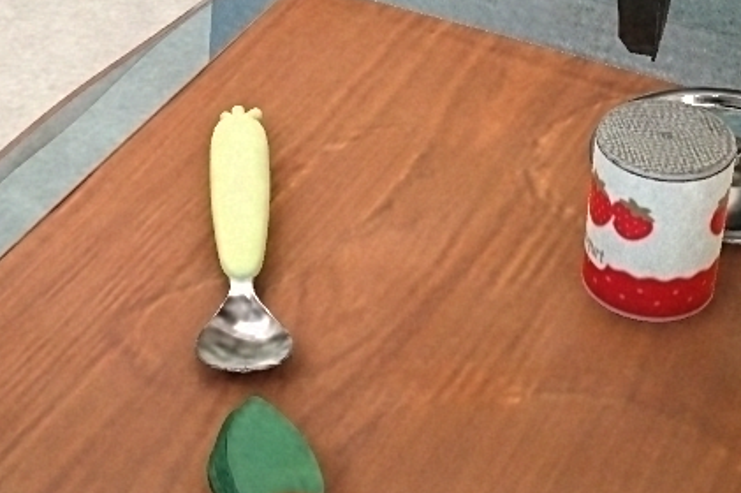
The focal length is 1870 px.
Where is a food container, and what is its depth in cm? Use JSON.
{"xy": [653, 159], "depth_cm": 59.8}
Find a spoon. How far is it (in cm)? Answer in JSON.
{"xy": [252, 328], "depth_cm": 62.0}
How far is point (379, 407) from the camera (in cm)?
59.0
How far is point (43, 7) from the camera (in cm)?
215.3
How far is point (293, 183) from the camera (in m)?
0.691
